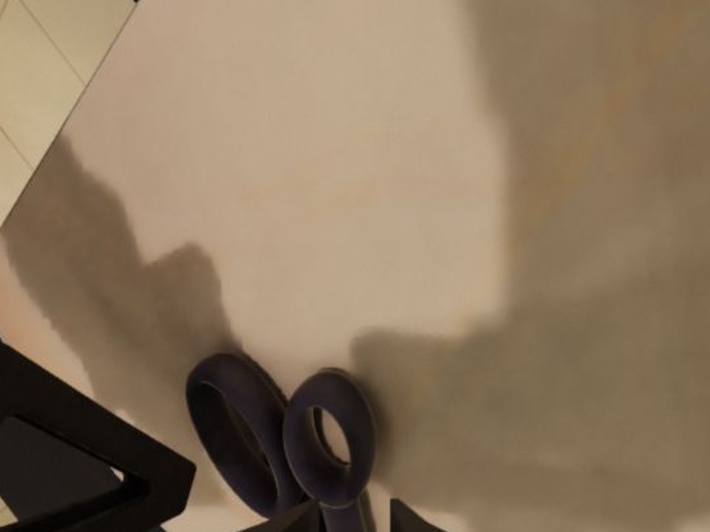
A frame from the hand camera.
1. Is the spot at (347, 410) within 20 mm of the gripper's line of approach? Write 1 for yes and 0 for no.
0
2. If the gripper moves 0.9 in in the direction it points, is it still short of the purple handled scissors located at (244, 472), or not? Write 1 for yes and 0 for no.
1
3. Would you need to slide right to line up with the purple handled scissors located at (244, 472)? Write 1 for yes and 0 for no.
0
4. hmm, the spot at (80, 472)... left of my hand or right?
left
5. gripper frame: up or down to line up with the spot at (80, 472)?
down
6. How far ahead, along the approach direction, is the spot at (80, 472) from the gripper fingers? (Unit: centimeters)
10.4
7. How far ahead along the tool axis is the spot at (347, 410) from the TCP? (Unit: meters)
0.009
